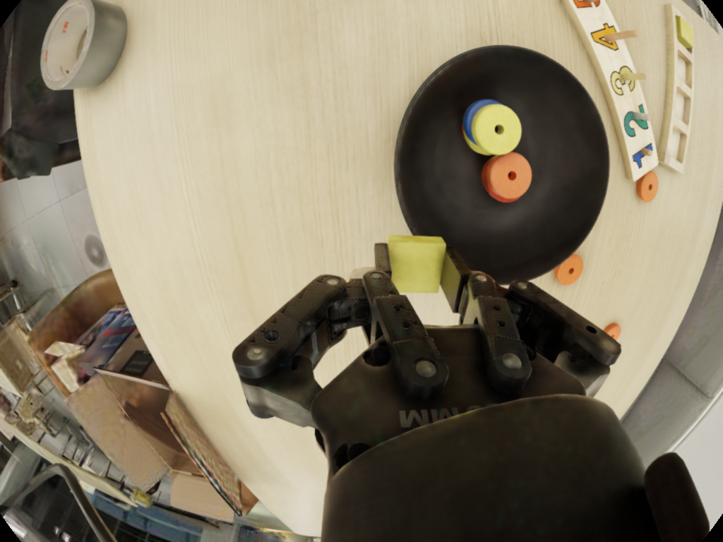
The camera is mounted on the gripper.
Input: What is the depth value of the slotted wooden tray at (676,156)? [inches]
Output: 8.0 inches
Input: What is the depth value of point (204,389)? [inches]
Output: 14.5 inches
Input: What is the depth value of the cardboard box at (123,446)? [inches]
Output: 16.5 inches
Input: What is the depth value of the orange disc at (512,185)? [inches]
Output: 8.1 inches
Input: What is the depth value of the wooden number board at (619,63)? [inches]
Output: 6.3 inches
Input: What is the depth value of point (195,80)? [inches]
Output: 7.6 inches
